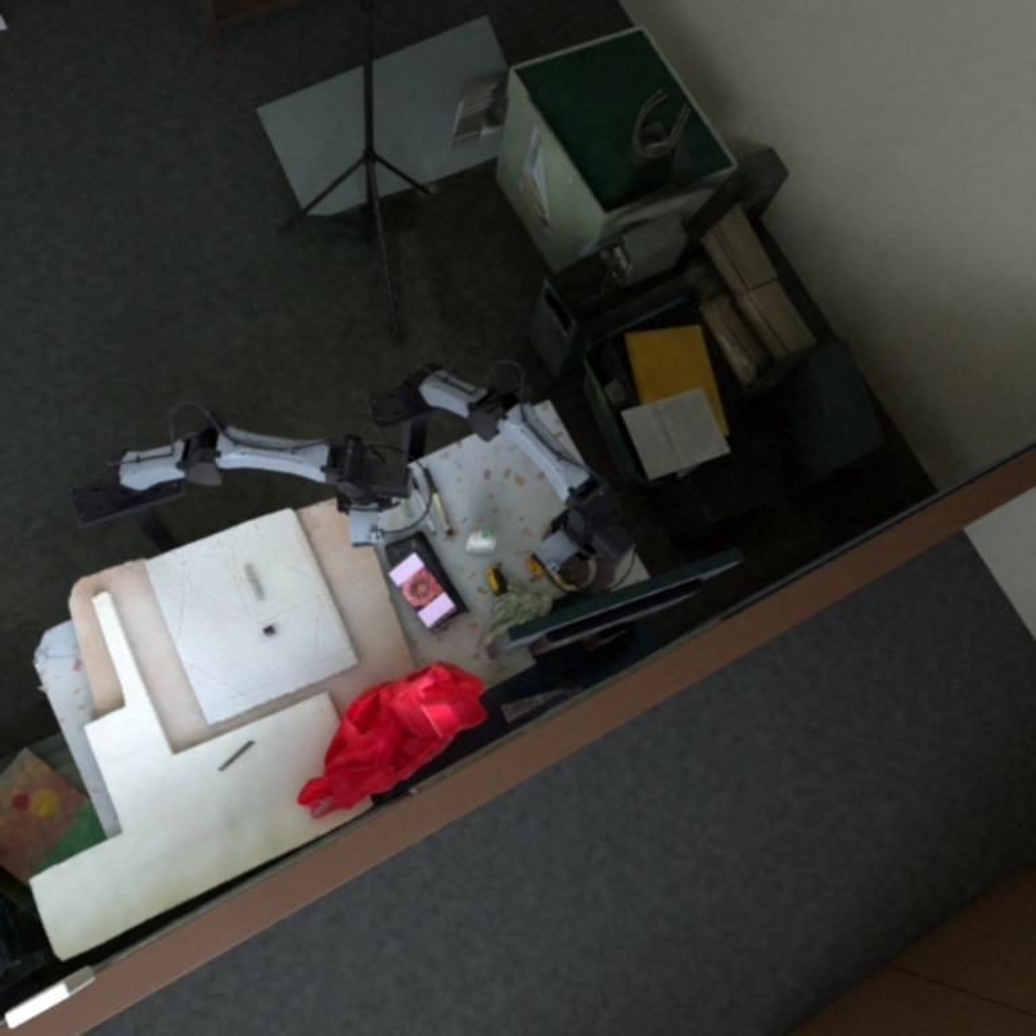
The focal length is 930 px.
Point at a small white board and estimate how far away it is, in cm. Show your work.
Position in the image: (220, 586)
Edge pixels: (218, 533), (283, 694)
Size in pixels = √((283 - 218)² + (694 - 533)²) = 174 px
True size ≈ 34.4 cm
Depth = focal length × true size / size in pixels = 930 × 34.4 / 174 = 183.9 cm
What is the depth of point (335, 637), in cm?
179.6
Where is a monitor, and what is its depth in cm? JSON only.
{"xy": [551, 640], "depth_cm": 159.5}
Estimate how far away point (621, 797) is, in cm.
247.6
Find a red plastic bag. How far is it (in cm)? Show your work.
Position in the image: (399, 715)
Edge pixels: (296, 800), (468, 671)
Size in pixels = √((468 - 296)² + (800 - 671)²) = 215 px
True size ≈ 37.9 cm
Depth = focal length × true size / size in pixels = 930 × 37.9 / 215 = 163.9 cm
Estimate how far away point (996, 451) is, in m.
2.589
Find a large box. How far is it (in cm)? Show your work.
Position in the image: (578, 101)
Edge pixels: (508, 199), (687, 90)
Size in pixels = √((687 - 508)² + (199 - 90)²) = 210 px
True size ≈ 61.7 cm
Depth = focal length × true size / size in pixels = 930 × 61.7 / 210 = 273.2 cm
